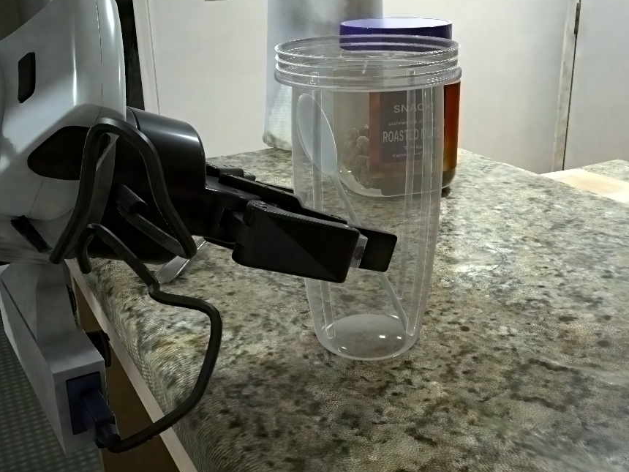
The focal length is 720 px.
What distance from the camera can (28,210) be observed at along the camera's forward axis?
289mm

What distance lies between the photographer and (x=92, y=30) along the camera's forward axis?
27.1 centimetres

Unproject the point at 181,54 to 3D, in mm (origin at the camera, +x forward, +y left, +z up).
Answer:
(2023, 372, 506)

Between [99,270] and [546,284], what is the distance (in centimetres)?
35.8

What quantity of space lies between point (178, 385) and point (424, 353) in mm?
154

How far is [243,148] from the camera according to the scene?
220.3 cm

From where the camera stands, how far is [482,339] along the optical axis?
472mm

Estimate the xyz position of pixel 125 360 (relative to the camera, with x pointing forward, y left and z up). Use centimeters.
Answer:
(60.5, 15.7, -10.3)

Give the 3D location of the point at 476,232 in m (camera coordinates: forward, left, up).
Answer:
(0.648, -0.146, 0.003)

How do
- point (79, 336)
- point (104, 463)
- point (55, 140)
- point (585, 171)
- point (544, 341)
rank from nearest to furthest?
point (55, 140) → point (79, 336) → point (544, 341) → point (104, 463) → point (585, 171)

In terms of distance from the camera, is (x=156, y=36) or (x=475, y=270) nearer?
(x=475, y=270)

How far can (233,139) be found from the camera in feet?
7.146

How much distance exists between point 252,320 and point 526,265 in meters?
0.228

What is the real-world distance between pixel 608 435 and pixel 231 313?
259 mm

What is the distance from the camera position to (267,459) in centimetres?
36.7

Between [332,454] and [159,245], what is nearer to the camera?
[159,245]

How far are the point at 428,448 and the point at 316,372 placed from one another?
9.4 cm

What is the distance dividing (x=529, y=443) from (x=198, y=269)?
308 mm

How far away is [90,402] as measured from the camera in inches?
11.24

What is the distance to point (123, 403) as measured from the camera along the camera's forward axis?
92.3cm

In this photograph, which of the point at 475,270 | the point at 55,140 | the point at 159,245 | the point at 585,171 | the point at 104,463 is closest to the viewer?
the point at 55,140

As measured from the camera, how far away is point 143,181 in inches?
12.70

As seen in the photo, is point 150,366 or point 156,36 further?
point 156,36
